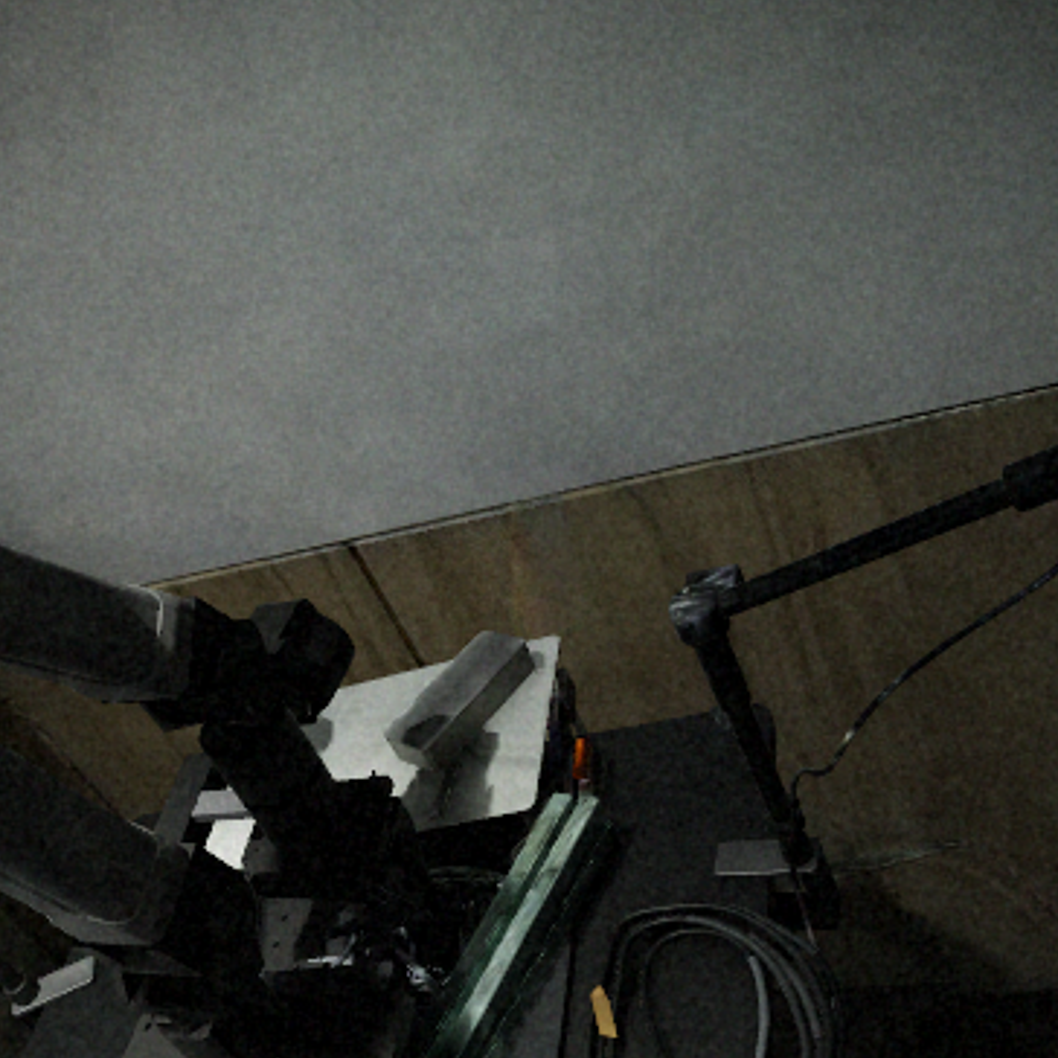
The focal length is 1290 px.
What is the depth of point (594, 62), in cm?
98.3
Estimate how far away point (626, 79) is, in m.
0.988
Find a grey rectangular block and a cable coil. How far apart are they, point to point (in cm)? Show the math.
Grey rectangular block: pixel (437, 725), depth ≈ 96.6 cm
Cable coil: pixel (603, 1015), depth ≈ 80.8 cm
Offset across the image ≈ 21.3 cm
Depth offset = 96.6 - 80.8 = 15.8 cm
Distance = sqrt(offset across the image^2 + depth offset^2) = sqrt(21.3^2 + 15.8^2) = 26.5 cm
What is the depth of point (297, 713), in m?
0.820
